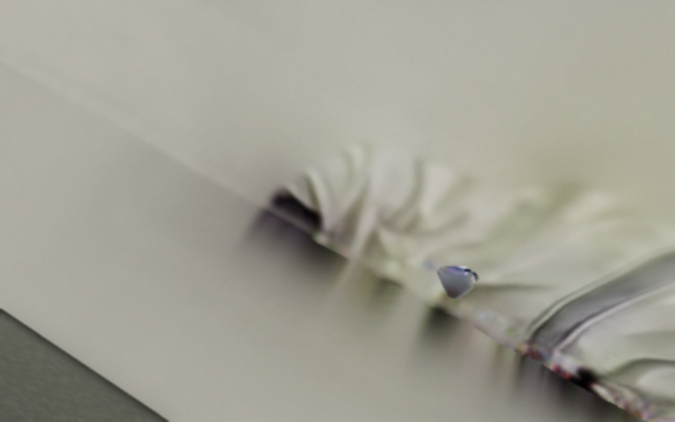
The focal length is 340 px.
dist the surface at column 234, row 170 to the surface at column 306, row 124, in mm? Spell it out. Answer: one hundred six millimetres
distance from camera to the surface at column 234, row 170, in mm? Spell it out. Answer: three hundred twenty-two millimetres
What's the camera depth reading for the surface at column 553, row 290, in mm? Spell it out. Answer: two hundred sixty-seven millimetres
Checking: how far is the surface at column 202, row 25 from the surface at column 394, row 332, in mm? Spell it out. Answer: two hundred seventy-three millimetres
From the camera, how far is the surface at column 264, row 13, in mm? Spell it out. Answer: one hundred ninety-five millimetres
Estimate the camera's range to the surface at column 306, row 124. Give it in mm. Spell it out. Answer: two hundred fifty-two millimetres
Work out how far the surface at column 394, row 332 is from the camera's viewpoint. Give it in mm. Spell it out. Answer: two hundred eighty-five millimetres
